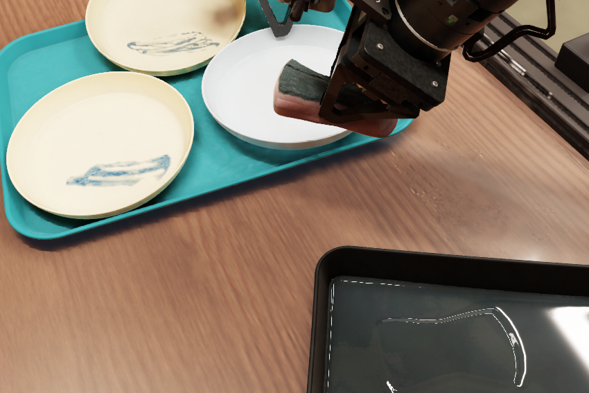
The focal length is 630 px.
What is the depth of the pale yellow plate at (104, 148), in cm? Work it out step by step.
Physical size ≈ 18.5 cm
Edges: (9, 176), (192, 115)
Apparent size = √((192 − 9)² + (176 − 115)²) = 193 px
Distance = focal length × physical size / apparent size = 630 × 18.5 / 193 = 60.4 cm
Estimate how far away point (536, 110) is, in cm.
61.4
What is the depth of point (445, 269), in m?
0.484
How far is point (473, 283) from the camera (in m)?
0.488
